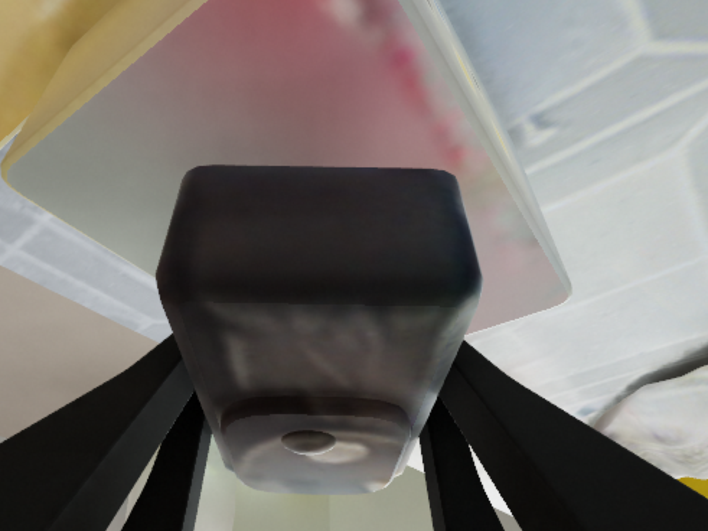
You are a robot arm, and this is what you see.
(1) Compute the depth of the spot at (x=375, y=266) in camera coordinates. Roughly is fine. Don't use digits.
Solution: seven centimetres
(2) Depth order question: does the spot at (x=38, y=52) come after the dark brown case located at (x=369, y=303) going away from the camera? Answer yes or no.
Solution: yes
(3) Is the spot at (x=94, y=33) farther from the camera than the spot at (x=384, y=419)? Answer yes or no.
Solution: yes
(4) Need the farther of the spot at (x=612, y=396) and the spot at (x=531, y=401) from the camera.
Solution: the spot at (x=612, y=396)
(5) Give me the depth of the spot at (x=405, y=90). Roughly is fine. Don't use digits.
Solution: ten centimetres
